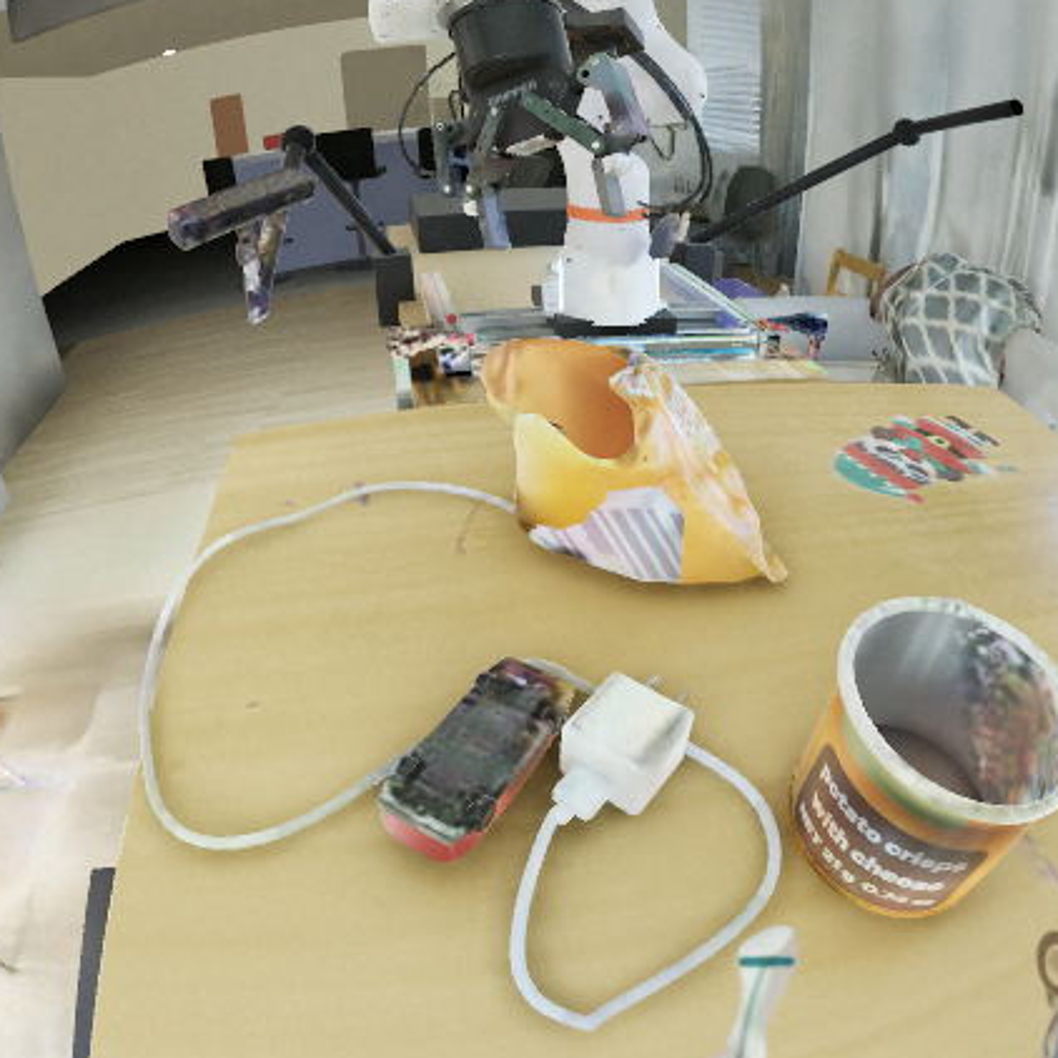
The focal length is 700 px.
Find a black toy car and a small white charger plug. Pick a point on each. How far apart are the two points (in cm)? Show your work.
Black toy car: pixel (457, 803), depth ~ 19.0 cm
Small white charger plug: pixel (615, 748), depth ~ 20.0 cm
Difference across the image ~ 4.8 cm
Depth difference = 20.0 - 19.0 = 1.0 cm
Distance = sqrt(difference across the image**2 + depth difference**2) = sqrt(4.8**2 + 1.0**2) = 4.9 cm
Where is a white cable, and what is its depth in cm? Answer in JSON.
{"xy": [585, 798], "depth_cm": 19.7}
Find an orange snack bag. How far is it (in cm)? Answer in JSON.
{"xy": [590, 492], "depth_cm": 26.9}
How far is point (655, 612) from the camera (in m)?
0.280
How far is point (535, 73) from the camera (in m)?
0.351
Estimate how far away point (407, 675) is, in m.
0.261
